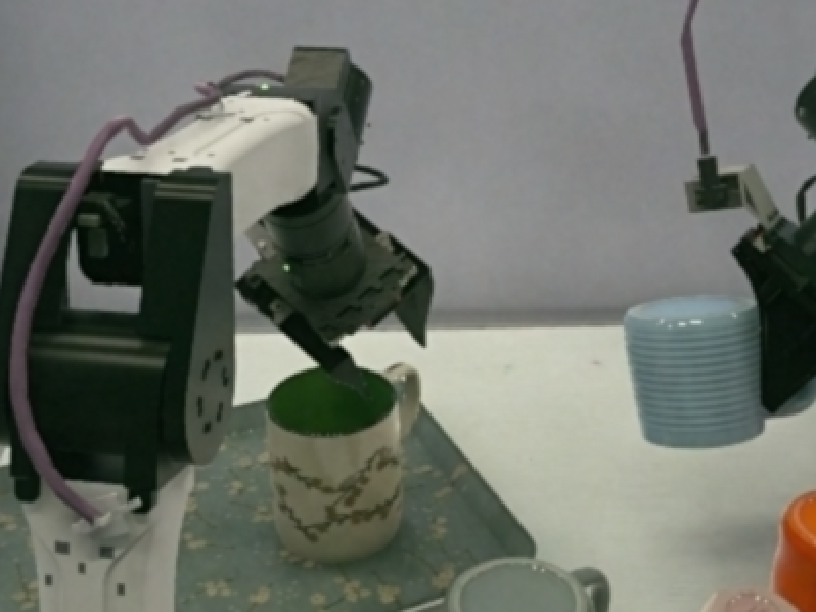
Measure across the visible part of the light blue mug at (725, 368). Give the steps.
Real size: about 11.4 cm
Edges: (713, 294), (737, 443)
Size in pixels = sqrt((737 - 713)^2 + (443 - 294)^2) = 151 px
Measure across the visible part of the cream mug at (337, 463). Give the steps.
Real size: about 9.9 cm
Edges: (270, 467), (400, 461)
Size in pixels = sqrt((400 - 270)^2 + (467 - 461)^2) = 130 px
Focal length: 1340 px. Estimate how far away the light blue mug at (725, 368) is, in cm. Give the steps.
Distance from the camera = focal length * real size / size in pixels = 1340 * 11.4 / 151 = 101.2 cm
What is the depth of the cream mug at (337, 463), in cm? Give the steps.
Distance from the camera = focal length * real size / size in pixels = 1340 * 9.9 / 130 = 102.0 cm
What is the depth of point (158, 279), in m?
0.566
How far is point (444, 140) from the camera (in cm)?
131.9
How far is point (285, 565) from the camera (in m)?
1.025
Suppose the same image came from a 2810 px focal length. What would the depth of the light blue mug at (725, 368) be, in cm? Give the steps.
Distance from the camera = focal length * real size / size in pixels = 2810 * 11.4 / 151 = 212.1 cm
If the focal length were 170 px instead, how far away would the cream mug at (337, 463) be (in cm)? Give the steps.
Distance from the camera = focal length * real size / size in pixels = 170 * 9.9 / 130 = 12.9 cm
